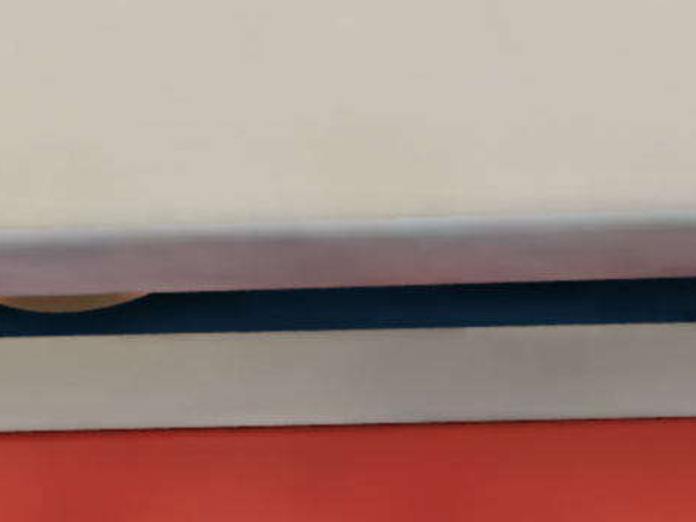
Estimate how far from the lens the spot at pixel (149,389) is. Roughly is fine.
7 cm
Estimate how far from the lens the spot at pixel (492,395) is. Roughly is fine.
7 cm
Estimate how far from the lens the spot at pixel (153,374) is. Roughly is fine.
7 cm
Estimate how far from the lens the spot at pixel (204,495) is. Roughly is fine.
7 cm
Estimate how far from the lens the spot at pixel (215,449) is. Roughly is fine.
7 cm
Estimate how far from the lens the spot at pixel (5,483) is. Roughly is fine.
7 cm
